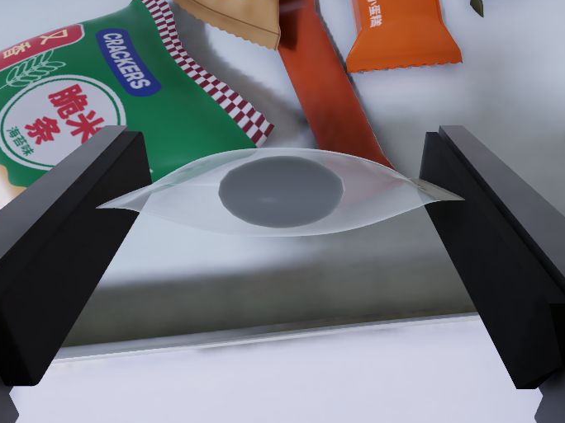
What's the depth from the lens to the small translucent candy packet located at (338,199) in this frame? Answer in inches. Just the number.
2.5

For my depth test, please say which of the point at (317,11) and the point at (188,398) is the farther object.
point at (317,11)

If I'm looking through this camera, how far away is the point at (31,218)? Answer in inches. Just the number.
2.1

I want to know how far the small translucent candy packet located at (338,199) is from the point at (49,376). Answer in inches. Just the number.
5.9

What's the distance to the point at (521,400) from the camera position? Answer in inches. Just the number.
6.2

